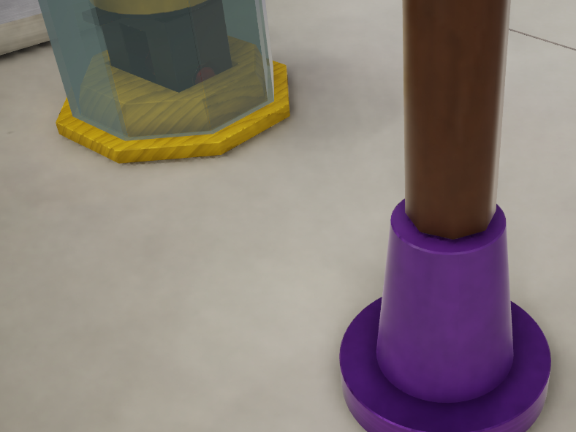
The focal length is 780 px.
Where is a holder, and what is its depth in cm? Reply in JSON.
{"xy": [468, 360], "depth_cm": 15.4}
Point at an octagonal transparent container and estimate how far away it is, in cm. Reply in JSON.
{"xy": [152, 10], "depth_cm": 22.8}
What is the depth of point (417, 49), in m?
0.124
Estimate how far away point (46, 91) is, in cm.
29.4
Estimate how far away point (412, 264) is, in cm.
14.5
